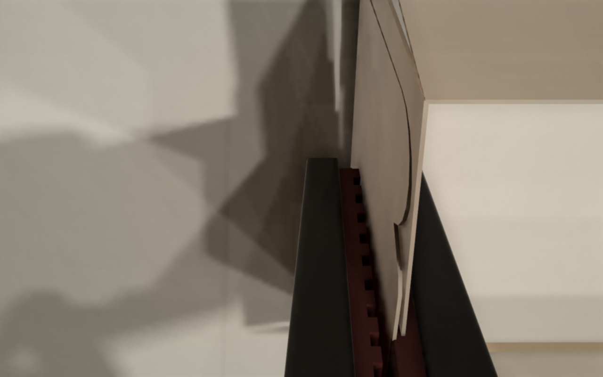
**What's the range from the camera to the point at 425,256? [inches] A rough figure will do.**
The scene depth at the point at 425,256 is 3 inches.

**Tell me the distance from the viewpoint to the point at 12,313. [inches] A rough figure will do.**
From the viewpoint of this photo, the point at 12,313 is 6 inches away.

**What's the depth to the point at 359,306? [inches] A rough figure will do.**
The range from the camera to the point at 359,306 is 3 inches.

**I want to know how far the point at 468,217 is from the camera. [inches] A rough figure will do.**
Looking through the camera, the point at 468,217 is about 5 inches away.

